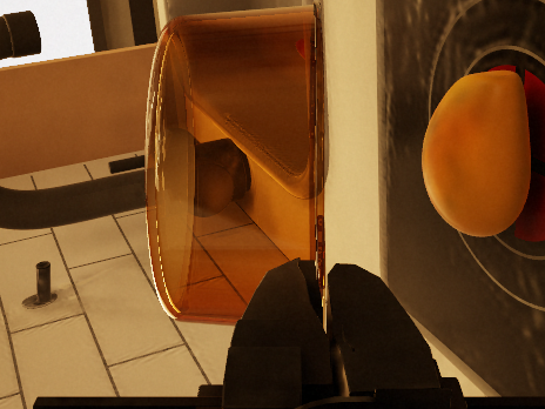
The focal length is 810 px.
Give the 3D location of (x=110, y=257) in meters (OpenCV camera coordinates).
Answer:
(-0.090, 0.030, 0.460)

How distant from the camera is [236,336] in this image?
0.144 meters

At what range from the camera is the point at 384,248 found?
0.320 meters

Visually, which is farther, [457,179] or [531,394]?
[531,394]

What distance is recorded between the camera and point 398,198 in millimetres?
300

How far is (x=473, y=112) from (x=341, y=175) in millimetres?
151

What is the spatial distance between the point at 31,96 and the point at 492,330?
399mm

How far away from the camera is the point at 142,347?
38.0 centimetres

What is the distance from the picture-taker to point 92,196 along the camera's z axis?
443 millimetres

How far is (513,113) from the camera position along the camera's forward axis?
0.200 m

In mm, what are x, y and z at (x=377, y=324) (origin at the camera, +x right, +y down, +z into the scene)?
(19, 22, 149)

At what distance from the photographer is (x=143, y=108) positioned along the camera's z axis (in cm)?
59.6

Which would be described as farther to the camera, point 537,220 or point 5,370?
point 5,370

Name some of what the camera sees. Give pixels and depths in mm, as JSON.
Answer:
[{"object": "tap", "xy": [125, 167], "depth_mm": 499}]

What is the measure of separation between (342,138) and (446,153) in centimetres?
13.2

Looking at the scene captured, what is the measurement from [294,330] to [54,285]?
1.041 ft

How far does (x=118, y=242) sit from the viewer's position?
47.6 cm

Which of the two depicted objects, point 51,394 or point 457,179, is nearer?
point 457,179
